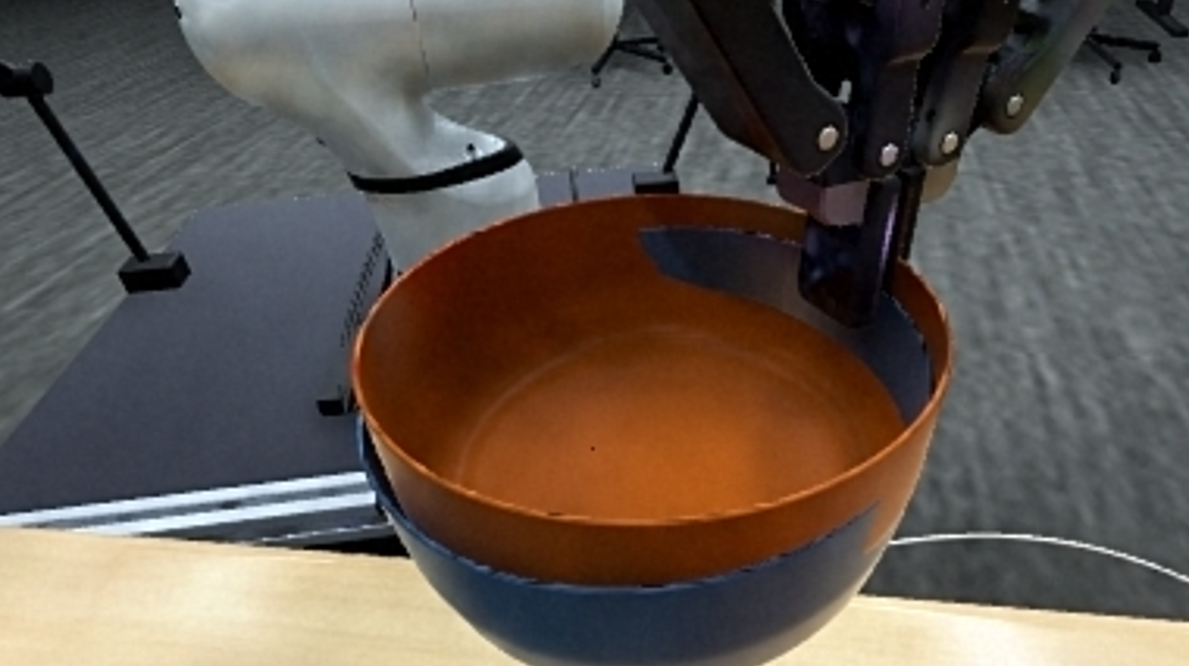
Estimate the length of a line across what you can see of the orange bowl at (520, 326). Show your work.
Actual size ≈ 12.0 cm
Opposite edges: (369, 433), (950, 340)
Size in pixels = √((950 − 369)² + (433 − 340)²) = 588 px
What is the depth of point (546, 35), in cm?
47.9
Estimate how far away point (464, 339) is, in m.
0.204
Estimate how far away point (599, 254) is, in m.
0.222
